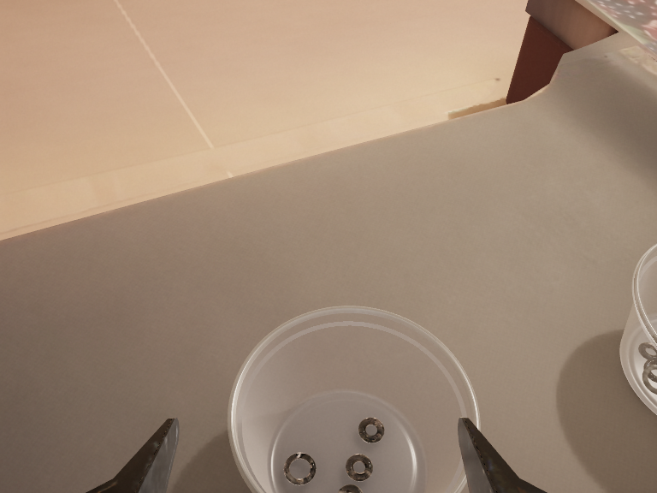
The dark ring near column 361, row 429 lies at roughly 0.33 m from the camera.
